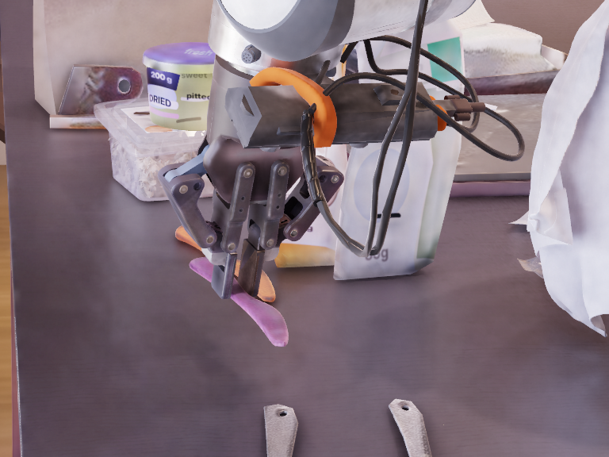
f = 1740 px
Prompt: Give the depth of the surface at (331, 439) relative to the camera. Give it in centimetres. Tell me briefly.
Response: Maybe 110.8 centimetres.

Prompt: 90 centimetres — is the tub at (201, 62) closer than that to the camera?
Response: no

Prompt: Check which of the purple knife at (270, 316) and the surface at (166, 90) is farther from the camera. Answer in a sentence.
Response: The more distant is the surface at (166, 90).

